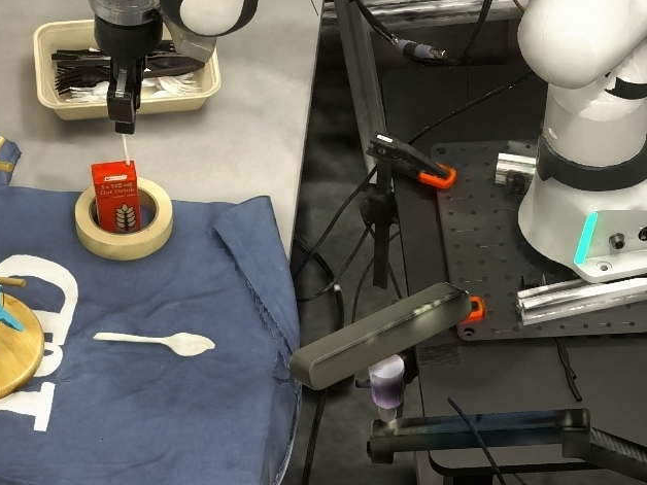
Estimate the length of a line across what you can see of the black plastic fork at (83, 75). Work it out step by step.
Actual span ≈ 6.0 cm
Opposite edges: (57, 79), (106, 72)
Span in the image = √((106 - 57)² + (79 - 72)²) = 49 px
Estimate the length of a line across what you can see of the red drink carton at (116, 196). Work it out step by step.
Actual span ≈ 4.8 cm
Opposite edges: (95, 199), (137, 194)
Span in the image = √((137 - 95)² + (199 - 194)²) = 42 px
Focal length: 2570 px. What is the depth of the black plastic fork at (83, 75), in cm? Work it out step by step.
Distance from the camera = focal length · actual span / span in the image = 2570 · 6.0 / 49 = 314.7 cm
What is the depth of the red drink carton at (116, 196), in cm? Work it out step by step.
Distance from the camera = focal length · actual span / span in the image = 2570 · 4.8 / 42 = 293.7 cm
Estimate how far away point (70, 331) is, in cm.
288.0
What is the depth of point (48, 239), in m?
2.977
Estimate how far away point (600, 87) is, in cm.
267.7
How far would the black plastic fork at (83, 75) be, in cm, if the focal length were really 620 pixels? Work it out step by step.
Distance from the camera = focal length · actual span / span in the image = 620 · 6.0 / 49 = 75.9 cm
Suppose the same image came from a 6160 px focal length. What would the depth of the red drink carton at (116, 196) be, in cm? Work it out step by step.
Distance from the camera = focal length · actual span / span in the image = 6160 · 4.8 / 42 = 704.0 cm
